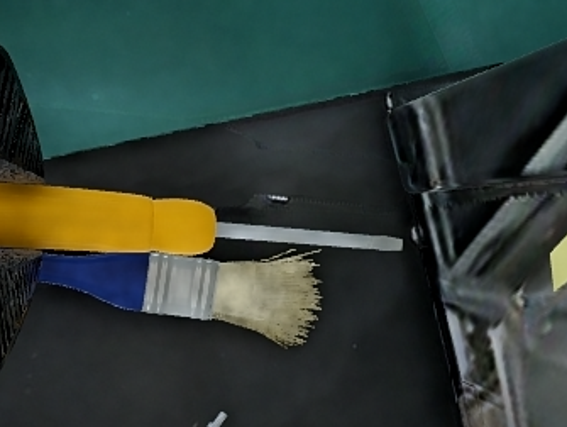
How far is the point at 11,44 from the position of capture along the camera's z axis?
0.250 m

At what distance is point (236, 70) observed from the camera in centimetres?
27.2

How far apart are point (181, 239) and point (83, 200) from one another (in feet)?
0.099

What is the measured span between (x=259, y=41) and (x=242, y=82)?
0.018 m

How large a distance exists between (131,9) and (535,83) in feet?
0.501

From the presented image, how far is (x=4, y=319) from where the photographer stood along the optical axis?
15.9 cm

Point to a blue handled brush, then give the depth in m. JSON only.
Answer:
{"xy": [278, 312], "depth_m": 0.267}

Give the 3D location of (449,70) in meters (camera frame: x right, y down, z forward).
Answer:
(0.071, -0.061, 0.296)

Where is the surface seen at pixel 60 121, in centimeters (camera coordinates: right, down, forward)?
(-8.5, -3.5, 25.4)

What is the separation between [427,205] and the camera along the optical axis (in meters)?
0.281

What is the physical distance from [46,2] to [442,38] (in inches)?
6.37

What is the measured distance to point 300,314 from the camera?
0.893ft

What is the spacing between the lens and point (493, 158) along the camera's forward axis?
8.62 inches

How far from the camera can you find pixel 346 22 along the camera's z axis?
0.931ft

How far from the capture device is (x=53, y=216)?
18.7cm
